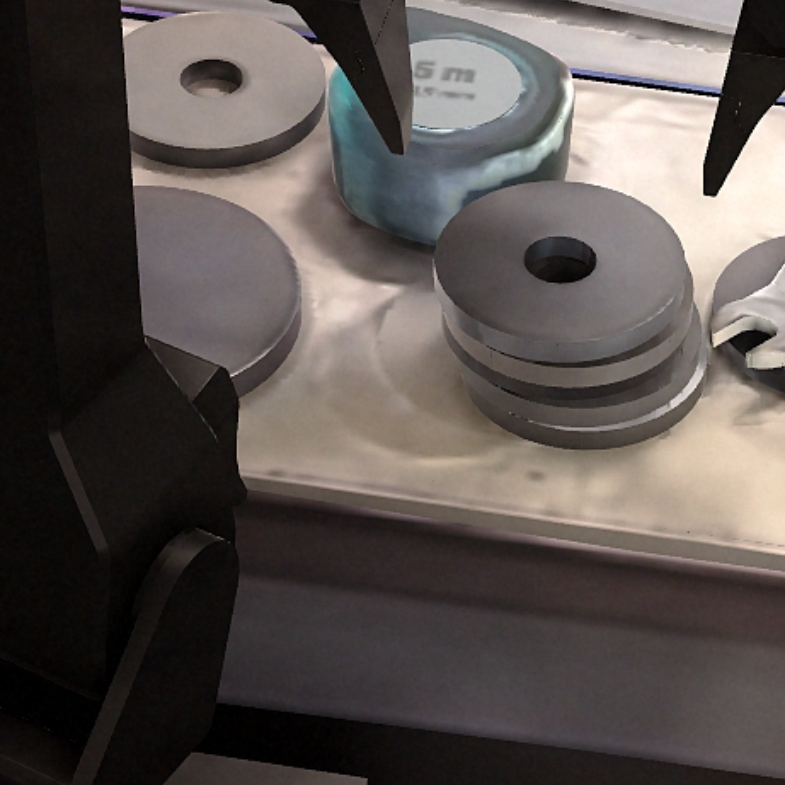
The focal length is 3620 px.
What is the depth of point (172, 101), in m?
1.163
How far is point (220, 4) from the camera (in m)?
1.228
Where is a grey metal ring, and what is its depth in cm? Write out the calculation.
Pixel: (481, 300)
Edge pixels: (434, 271), (686, 271)
Apparent size = 686 − 434 = 252 px
Real size ≈ 7.4 cm
Depth = focal length × real size / apparent size = 3620 × 7.4 / 252 = 106.3 cm
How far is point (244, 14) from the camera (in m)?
1.200
